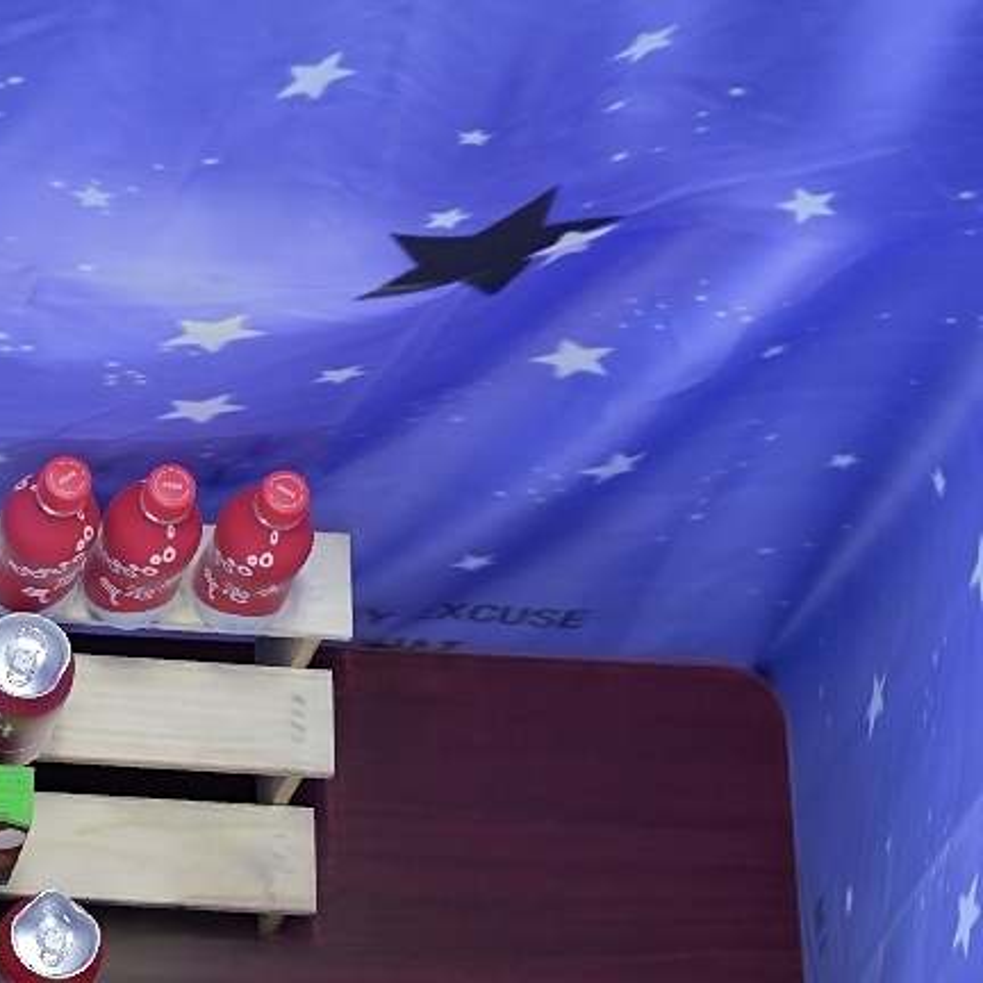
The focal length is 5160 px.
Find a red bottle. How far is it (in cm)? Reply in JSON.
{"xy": [246, 560], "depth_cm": 305.1}
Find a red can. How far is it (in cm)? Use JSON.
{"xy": [3, 674], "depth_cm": 306.2}
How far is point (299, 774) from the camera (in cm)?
319.4
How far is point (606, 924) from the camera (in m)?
3.311
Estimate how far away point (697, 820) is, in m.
3.352
